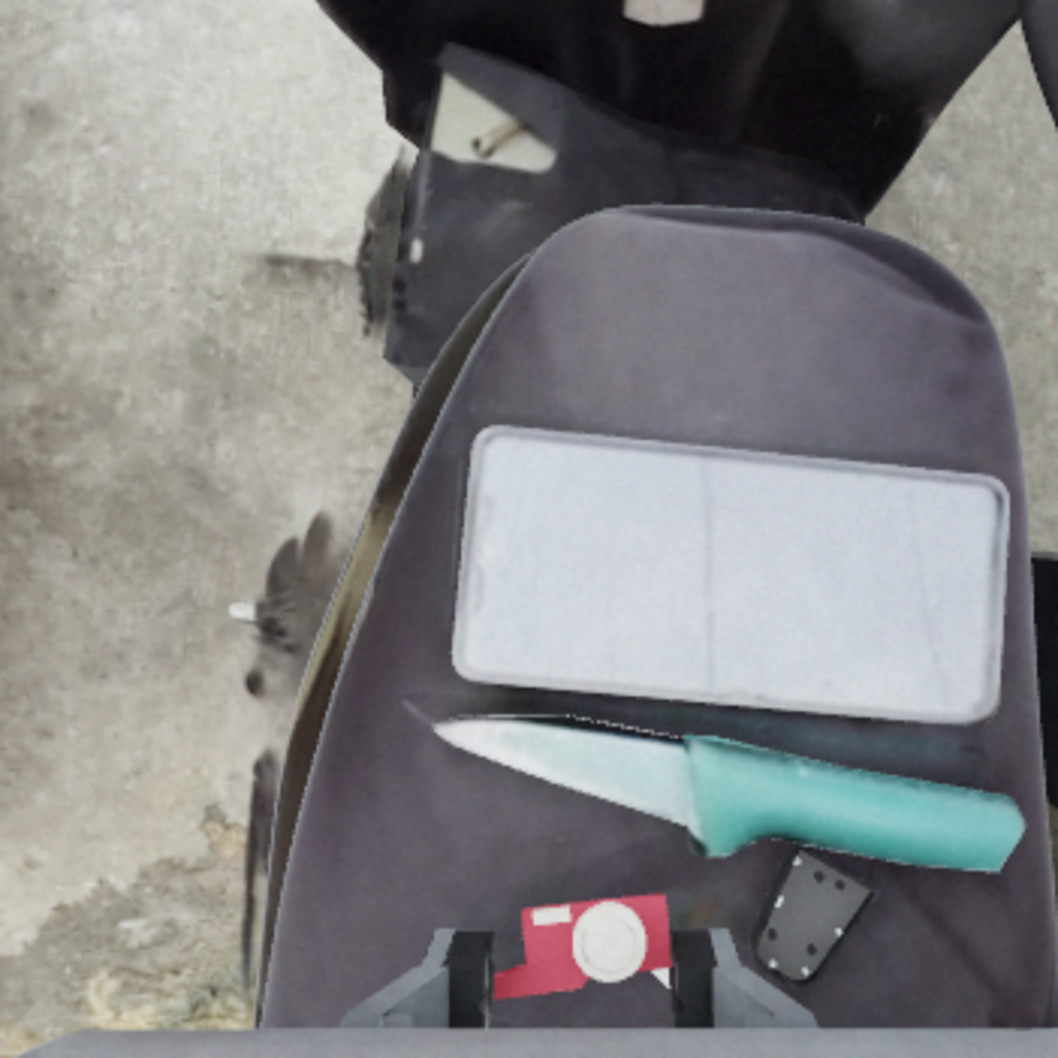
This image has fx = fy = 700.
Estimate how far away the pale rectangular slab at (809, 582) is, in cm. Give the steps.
Real size ≈ 16.5 cm
Edge pixels: (461, 551), (1003, 600)
Size in pixels = √((1003 - 461)² + (600 - 551)²) = 544 px
Distance from the camera = focal length × real size / size in pixels = 700 × 16.5 / 544 = 21.2 cm
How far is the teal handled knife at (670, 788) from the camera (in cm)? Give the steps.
Real size ≈ 16.7 cm
Edge pixels: (455, 745), (1006, 856)
Size in pixels = √((1006 - 455)² + (856 - 745)²) = 562 px
Distance from the camera = focal length × real size / size in pixels = 700 × 16.7 / 562 = 20.8 cm
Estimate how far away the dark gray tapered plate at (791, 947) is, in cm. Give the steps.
Real size ≈ 3.9 cm
Edge pixels: (773, 976), (838, 862)
Size in pixels = √((838 - 773)² + (976 - 862)²) = 131 px
Distance from the camera = focal length × real size / size in pixels = 700 × 3.9 / 131 = 20.8 cm
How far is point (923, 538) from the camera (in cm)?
21.4
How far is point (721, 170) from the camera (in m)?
0.43
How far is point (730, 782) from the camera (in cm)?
20.5
